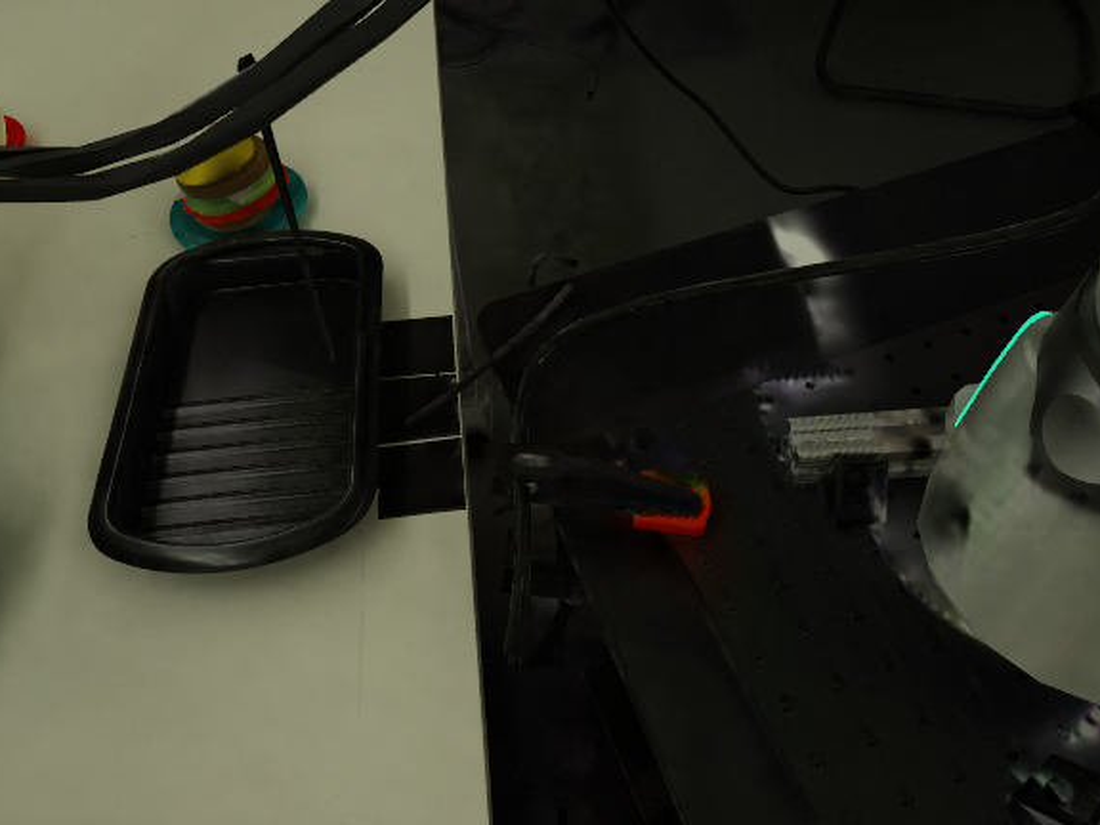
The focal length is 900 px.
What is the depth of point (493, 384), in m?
1.58
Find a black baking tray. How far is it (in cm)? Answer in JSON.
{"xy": [214, 373], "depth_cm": 57.0}
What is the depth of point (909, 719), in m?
0.39
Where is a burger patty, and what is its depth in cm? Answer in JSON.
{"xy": [214, 190], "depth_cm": 61.8}
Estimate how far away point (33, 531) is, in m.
0.51
